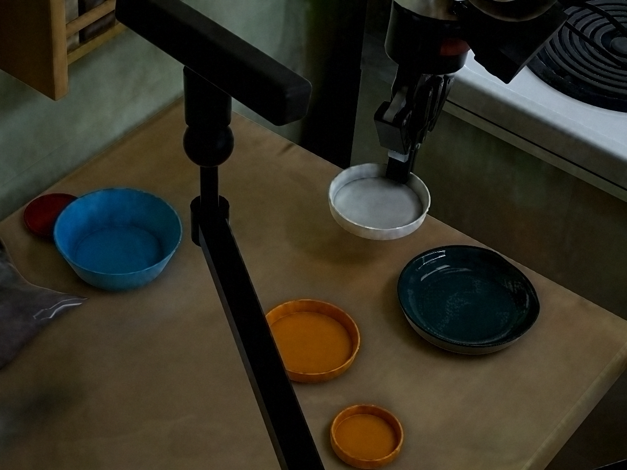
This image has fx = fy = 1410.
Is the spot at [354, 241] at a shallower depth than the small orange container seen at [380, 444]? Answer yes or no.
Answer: no
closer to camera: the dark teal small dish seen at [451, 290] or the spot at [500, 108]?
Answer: the dark teal small dish seen at [451, 290]
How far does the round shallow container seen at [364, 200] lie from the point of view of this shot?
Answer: 4.3 feet
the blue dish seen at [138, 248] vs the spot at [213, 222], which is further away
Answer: the blue dish seen at [138, 248]
